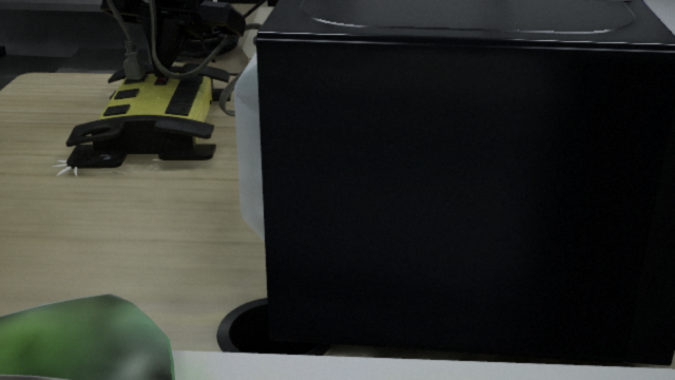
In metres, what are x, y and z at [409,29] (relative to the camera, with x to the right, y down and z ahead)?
(0.046, -0.102, 0.527)

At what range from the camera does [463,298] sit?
587 millimetres

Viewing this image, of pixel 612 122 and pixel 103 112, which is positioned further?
pixel 103 112

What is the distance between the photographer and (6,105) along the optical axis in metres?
1.124

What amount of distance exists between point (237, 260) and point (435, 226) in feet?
0.852

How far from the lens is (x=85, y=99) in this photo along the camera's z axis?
45.00 inches

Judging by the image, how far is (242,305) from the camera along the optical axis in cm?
69.6

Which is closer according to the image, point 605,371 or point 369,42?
point 605,371

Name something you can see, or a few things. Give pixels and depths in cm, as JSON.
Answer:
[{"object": "yellow power strip", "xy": [161, 114], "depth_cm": 98.2}, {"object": "gray cord", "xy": [154, 26], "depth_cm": 104.7}, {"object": "gray plug", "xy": [132, 70], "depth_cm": 108.0}]

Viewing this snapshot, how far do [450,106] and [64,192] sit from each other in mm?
518

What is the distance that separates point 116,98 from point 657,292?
70.6cm

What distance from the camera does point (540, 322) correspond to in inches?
23.20

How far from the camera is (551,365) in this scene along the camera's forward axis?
1.165 ft

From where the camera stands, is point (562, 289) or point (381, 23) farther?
point (562, 289)

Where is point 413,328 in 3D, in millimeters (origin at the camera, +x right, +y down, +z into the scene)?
(56, 101, 603)

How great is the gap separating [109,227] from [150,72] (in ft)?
1.168

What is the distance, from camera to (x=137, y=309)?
371mm

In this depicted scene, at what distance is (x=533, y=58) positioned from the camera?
1.658 ft
